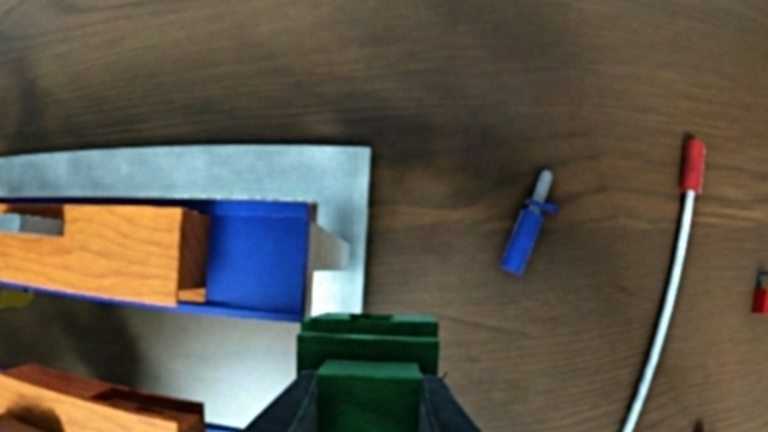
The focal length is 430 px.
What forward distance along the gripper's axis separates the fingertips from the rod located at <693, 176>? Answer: About 18.7 centimeters, forward only.
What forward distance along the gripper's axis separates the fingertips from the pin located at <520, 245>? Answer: About 16.4 centimeters, forward only.
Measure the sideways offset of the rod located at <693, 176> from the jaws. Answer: 23.2 centimeters right or so.
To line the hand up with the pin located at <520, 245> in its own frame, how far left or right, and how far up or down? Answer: You'd move 8.6 centimeters right and 3.9 centimeters down.
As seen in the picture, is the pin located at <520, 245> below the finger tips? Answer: No.
